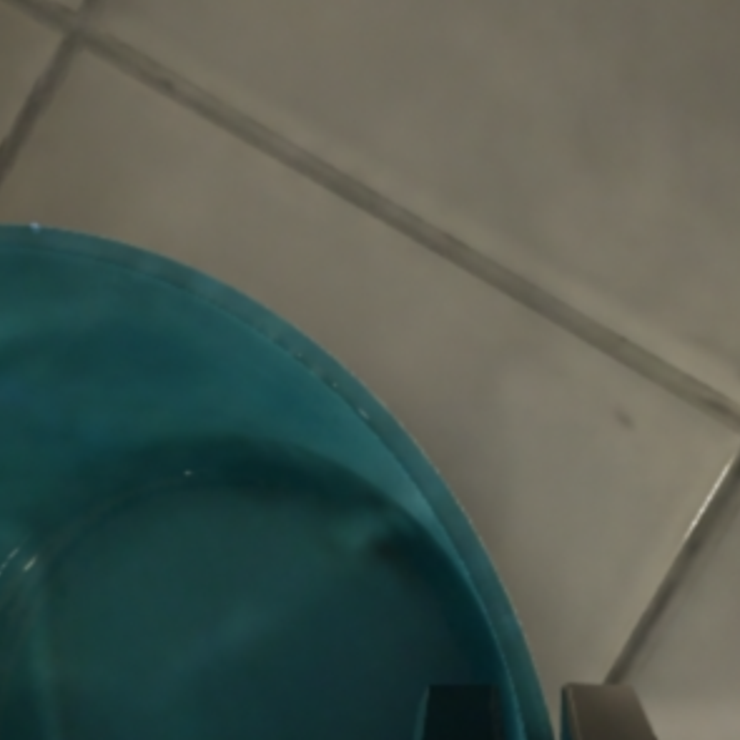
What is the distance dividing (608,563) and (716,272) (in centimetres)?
3.9

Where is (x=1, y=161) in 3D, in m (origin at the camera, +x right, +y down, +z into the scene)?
(-0.053, -0.030, 0.224)

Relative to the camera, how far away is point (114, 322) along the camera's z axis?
140 millimetres

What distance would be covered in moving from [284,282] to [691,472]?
0.197ft

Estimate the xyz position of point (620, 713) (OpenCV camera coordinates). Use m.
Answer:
(0.020, 0.027, 0.121)

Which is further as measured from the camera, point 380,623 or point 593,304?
point 593,304

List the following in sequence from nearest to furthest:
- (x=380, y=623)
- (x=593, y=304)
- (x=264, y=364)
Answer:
(x=264, y=364) < (x=380, y=623) < (x=593, y=304)

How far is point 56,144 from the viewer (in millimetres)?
221

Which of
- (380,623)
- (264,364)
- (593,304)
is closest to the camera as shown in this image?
(264,364)

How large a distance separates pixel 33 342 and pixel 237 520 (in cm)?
4.0

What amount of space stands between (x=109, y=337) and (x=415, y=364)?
0.065 meters

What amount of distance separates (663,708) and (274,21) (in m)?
0.106

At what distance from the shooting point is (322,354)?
11.6 cm

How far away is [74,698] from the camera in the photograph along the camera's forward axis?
18.2cm

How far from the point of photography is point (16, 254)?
0.417ft

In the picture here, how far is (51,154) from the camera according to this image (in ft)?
0.727

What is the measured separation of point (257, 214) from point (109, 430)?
0.051 meters

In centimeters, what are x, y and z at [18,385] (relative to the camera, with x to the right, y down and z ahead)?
(-3.5, 0.1, 15.7)

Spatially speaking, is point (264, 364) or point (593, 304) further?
point (593, 304)

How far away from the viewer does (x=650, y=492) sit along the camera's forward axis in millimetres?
192

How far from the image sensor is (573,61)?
0.656 feet

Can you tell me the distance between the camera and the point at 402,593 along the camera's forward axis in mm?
171
